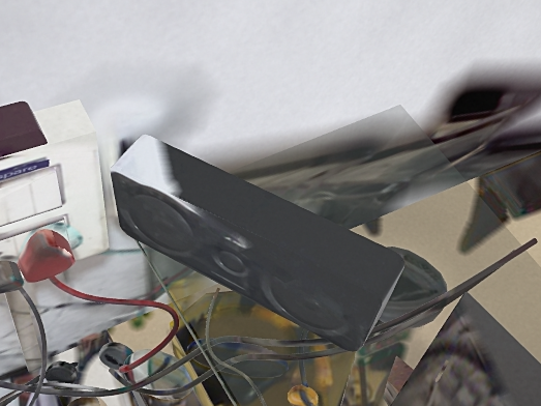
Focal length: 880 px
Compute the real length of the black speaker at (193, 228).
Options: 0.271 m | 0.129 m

0.271 m

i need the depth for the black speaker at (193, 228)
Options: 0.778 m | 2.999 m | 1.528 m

0.778 m

